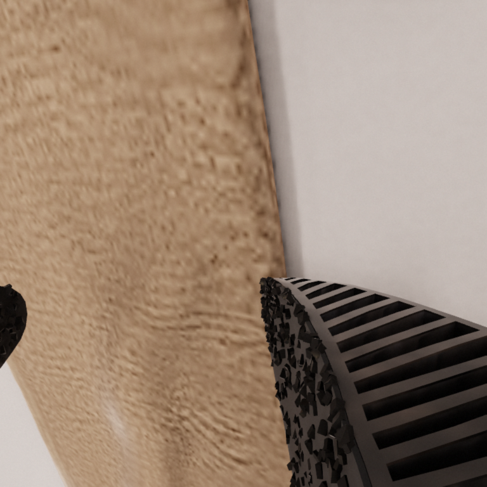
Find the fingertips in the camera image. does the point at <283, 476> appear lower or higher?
lower

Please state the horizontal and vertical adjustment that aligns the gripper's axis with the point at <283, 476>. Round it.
right by 3 centimetres, down by 10 centimetres

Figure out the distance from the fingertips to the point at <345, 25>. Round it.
about 6 centimetres

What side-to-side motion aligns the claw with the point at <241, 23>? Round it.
right by 2 centimetres

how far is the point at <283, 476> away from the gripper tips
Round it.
about 11 centimetres

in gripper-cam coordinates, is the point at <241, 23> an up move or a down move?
up

